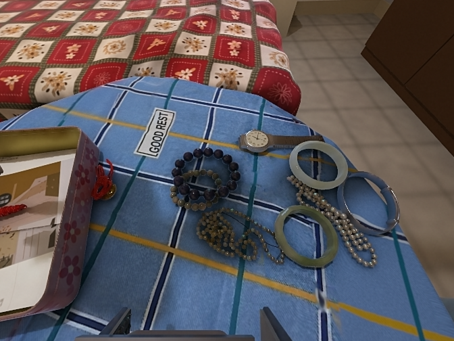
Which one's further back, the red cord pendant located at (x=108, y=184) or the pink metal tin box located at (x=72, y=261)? the red cord pendant
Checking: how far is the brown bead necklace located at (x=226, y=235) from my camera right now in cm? 20.1 cm
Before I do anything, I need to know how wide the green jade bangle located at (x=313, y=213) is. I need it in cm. 6.4 cm
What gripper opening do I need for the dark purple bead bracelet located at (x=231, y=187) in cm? 8.8 cm
